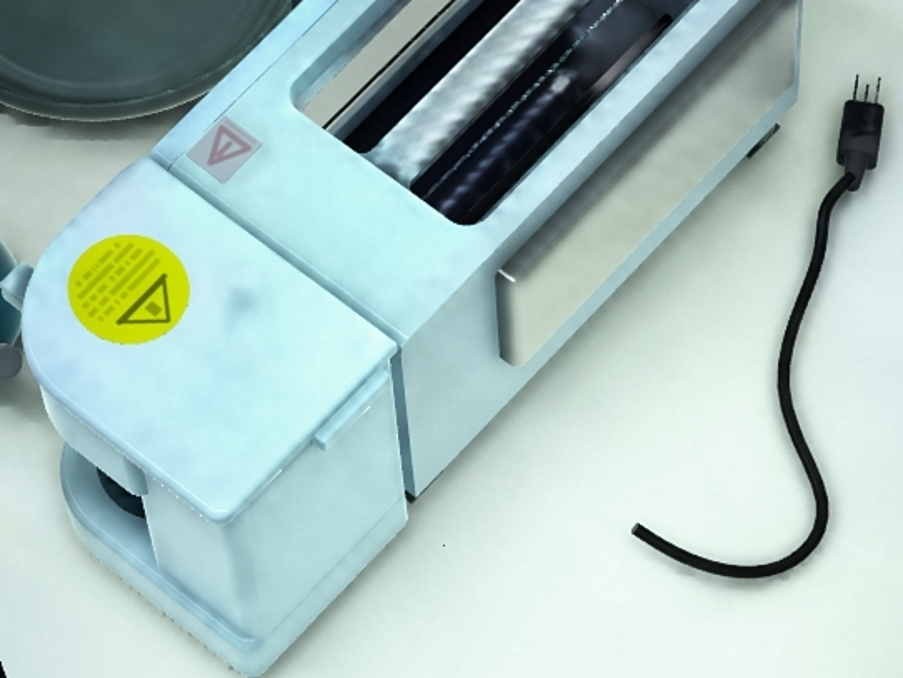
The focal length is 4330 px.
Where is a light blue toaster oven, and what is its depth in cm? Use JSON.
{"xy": [284, 332], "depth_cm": 216.0}
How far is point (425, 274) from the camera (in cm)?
217.9
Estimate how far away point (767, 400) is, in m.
2.37
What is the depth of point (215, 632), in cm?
227.1
